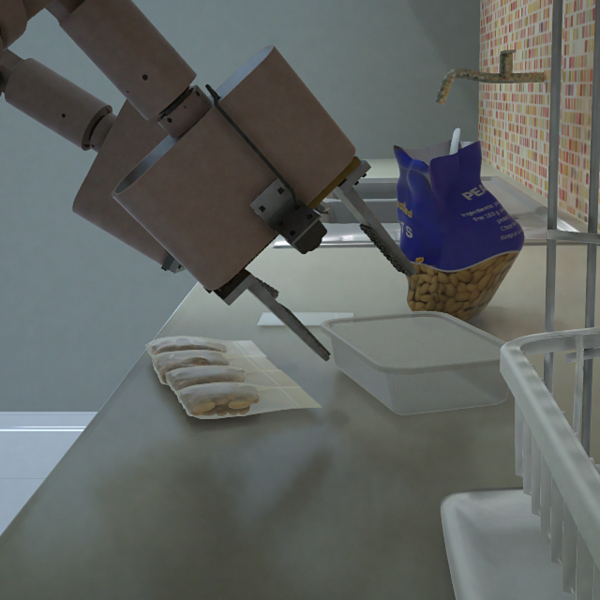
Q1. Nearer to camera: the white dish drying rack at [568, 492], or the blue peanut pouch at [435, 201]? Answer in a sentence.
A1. Looking at the white dish drying rack at [568, 492] and the blue peanut pouch at [435, 201], the camera sits closer to the white dish drying rack.

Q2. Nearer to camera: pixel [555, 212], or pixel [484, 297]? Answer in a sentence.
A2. Looking at pixel [555, 212] and pixel [484, 297], the camera sits closer to pixel [555, 212].

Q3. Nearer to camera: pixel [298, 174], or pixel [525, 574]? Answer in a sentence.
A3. Looking at pixel [298, 174] and pixel [525, 574], the camera sits closer to pixel [525, 574].

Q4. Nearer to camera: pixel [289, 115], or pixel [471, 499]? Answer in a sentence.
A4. Looking at pixel [289, 115] and pixel [471, 499], the camera sits closer to pixel [471, 499].

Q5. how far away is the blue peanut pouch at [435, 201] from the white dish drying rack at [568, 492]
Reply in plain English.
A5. Straight-line distance, the white dish drying rack at [568, 492] to the blue peanut pouch at [435, 201]: 0.654 meters.

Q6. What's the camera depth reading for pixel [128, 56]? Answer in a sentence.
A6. The distance from the camera to pixel [128, 56] is 0.651 meters.

